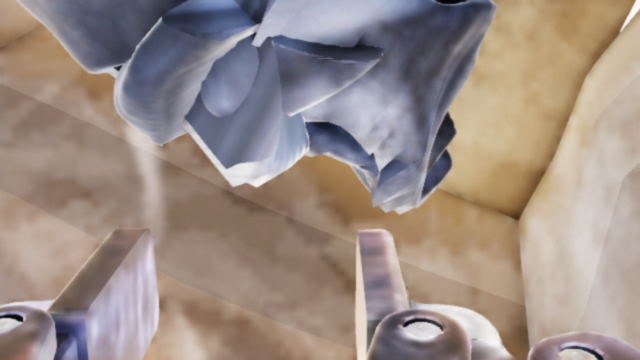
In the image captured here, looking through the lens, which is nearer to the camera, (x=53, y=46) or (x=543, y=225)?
(x=543, y=225)

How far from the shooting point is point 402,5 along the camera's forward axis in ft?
0.550

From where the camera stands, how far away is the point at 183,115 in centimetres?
18.0

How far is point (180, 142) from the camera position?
12.89 inches

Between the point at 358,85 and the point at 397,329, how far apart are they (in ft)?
0.358

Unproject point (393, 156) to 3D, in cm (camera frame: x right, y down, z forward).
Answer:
(2.3, -0.7, 20.6)

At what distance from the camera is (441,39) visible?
18.2cm

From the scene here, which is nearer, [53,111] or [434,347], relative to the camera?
[434,347]

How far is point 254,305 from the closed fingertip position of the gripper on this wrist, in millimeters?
123

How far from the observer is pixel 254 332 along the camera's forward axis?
9.23 inches

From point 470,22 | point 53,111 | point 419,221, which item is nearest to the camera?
point 470,22

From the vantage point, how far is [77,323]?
9.0 centimetres

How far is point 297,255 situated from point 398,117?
11.2 centimetres

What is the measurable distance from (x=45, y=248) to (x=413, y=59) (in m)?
0.145

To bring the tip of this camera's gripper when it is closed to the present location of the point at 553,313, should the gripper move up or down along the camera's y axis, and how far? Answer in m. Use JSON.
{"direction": "down", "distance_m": 0.036}

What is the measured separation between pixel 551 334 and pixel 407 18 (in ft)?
0.489

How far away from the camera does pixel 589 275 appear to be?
227 millimetres

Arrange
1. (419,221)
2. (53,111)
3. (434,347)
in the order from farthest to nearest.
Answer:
(419,221) > (53,111) > (434,347)

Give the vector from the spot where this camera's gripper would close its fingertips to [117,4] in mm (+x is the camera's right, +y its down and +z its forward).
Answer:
(-38, -61, 35)

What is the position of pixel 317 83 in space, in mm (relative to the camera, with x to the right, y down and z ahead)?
(-1, -25, 169)

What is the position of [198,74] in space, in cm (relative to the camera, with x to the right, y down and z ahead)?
(-3.1, -2.7, 16.6)

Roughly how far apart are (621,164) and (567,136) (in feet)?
0.440

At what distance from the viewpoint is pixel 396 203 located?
0.228 metres

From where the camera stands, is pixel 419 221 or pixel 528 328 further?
pixel 419 221

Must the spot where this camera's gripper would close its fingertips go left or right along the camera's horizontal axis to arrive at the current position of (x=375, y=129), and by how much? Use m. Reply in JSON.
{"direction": "right", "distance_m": 0.030}

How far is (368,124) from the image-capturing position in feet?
0.621

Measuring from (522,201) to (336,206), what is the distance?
0.391 ft
